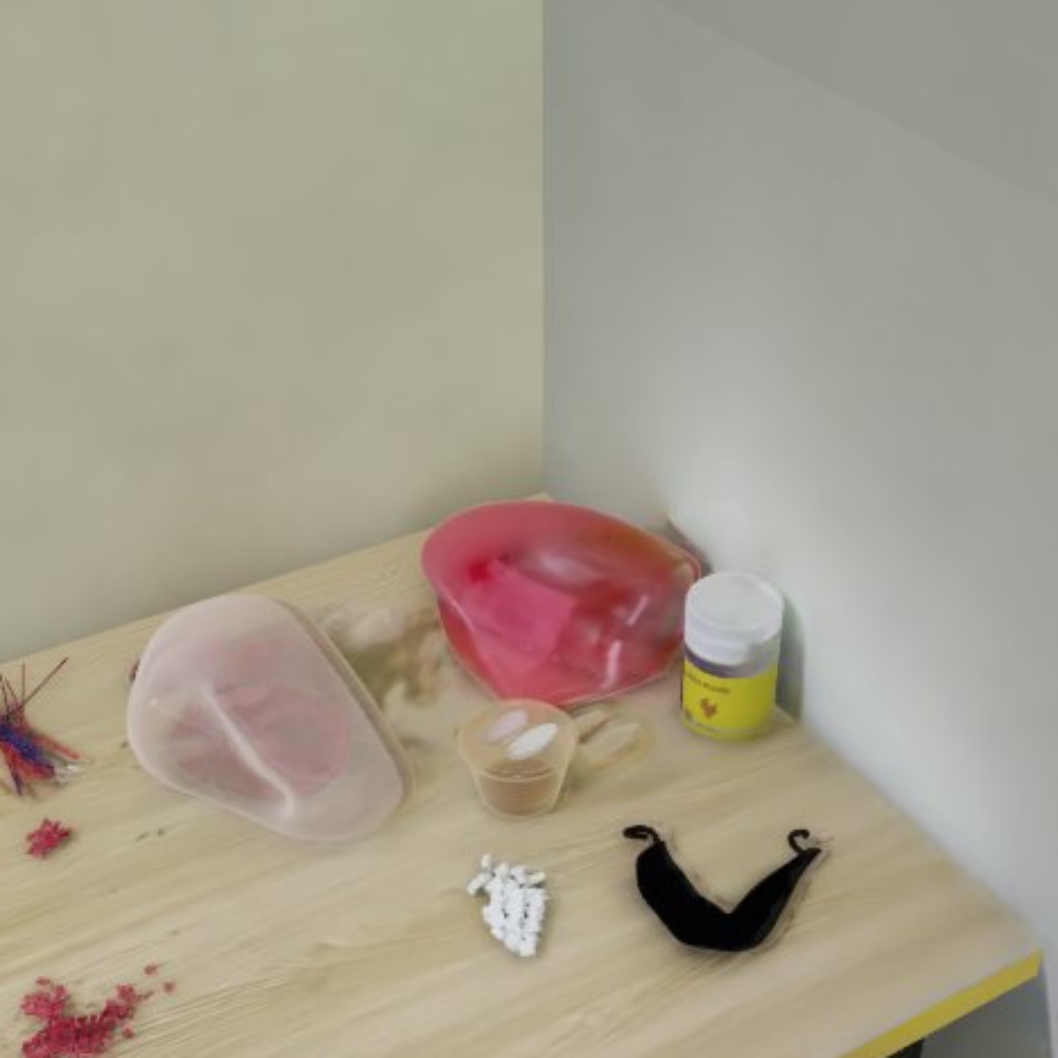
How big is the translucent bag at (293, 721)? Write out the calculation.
Physical span ≈ 19.4 cm
Endpoints: (142, 657), (413, 772)
Span in the image = sqrt((413 - 142)^2 + (772 - 657)^2) = 294 px
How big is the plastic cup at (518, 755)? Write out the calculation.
Physical span ≈ 8.3 cm
Endpoints: (518, 699), (518, 817)
Span in the image = 817 - 699 = 118 px
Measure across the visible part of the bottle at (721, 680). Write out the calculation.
Physical span ≈ 6.6 cm
Endpoints: (683, 677), (774, 686)
Span in the image = sqrt((774 - 683)^2 + (686 - 677)^2) = 91 px
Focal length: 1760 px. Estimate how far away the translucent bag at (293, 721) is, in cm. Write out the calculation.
Depth = focal length * physical span / span in the image = 1760 * 19.4 / 294 = 116.1 cm
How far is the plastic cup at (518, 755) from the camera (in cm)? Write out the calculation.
Depth = focal length * physical span / span in the image = 1760 * 8.3 / 118 = 123.8 cm
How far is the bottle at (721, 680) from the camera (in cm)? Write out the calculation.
Depth = focal length * physical span / span in the image = 1760 * 6.6 / 91 = 127.6 cm
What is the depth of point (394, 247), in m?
1.312
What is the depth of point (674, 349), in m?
1.268
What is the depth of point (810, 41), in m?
1.033
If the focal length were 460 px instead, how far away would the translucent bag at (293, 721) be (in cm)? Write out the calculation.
Depth = focal length * physical span / span in the image = 460 * 19.4 / 294 = 30.4 cm
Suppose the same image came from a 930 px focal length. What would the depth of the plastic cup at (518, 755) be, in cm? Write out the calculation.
Depth = focal length * physical span / span in the image = 930 * 8.3 / 118 = 65.4 cm
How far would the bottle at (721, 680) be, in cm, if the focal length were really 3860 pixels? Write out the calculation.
Depth = focal length * physical span / span in the image = 3860 * 6.6 / 91 = 280.0 cm
